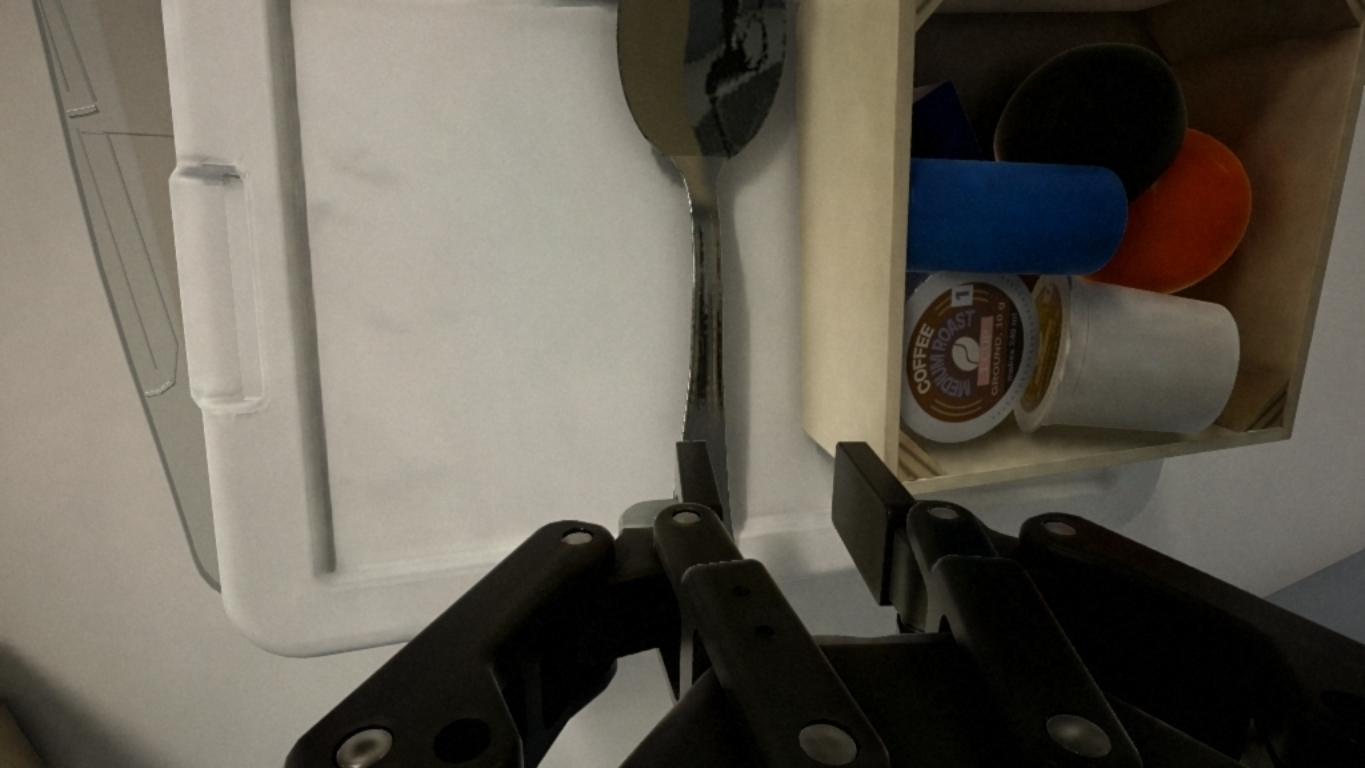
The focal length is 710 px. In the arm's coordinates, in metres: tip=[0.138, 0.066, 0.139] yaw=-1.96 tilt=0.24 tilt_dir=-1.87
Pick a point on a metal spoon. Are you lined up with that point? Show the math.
Metal spoon: at (685, 100)
Where the gripper would land: (708, 427)
Gap right in the image ≈ -0.002 m
Gap up in the image ≈ 0.092 m
Image right, in the arm's axes = (cos(yaw), sin(yaw)) = (cos(-1.96), sin(-1.96)) = (-0.379, -0.925)
Image up, in the arm's axes = (-sin(yaw), cos(yaw)) = (0.925, -0.379)
Move = gap right × image right + gap up × image up = -0.002 × (-0.379, -0.925) + 0.092 × (0.925, -0.379) = (0.086, -0.033) m
Target = tip + move = (0.138, 0.066) + (0.086, -0.033) = (0.224, 0.033) m
Length of the move = √(0.086² + (-0.033)²) = 0.092 m
Lined up (within 0.02 m)? 0.092 ≥ 0.02, so no
